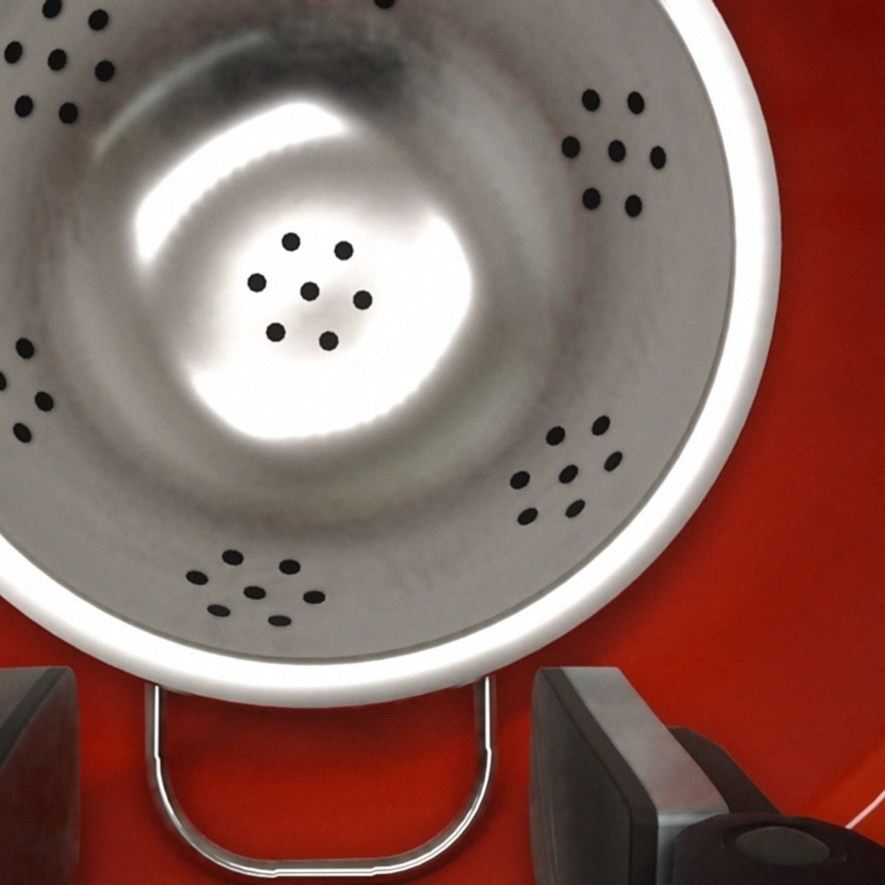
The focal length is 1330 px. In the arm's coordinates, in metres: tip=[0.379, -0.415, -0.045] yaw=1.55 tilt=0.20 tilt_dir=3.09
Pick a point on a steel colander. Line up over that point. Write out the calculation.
Steel colander: pixel (423, 297)
Going straight down, the gripper lands at: (310, 706)
Error right in the picture ≈ 0.014 m
Error up in the picture ≈ 0.052 m
Picture right, in the arm's axes = (cos(yaw), sin(yaw)) = (cos(1.55), sin(1.55)) = (0.021, 1.000)
Picture up, in the arm's axes = (-sin(yaw), cos(yaw)) = (-1.000, 0.021)
Move = error right × picture right + error up × picture up = 0.014 × (0.021, 1.000) + 0.052 × (-1.000, 0.021) = (-0.052, 0.015) m
Goal = tip + move = (0.379, -0.415) + (-0.052, 0.015) = (0.327, -0.400) m
Length of the move = √((-0.052)² + 0.015²) = 0.054 m
Lined up already (within 0.02 m)? 0.054 ≥ 0.02, so no
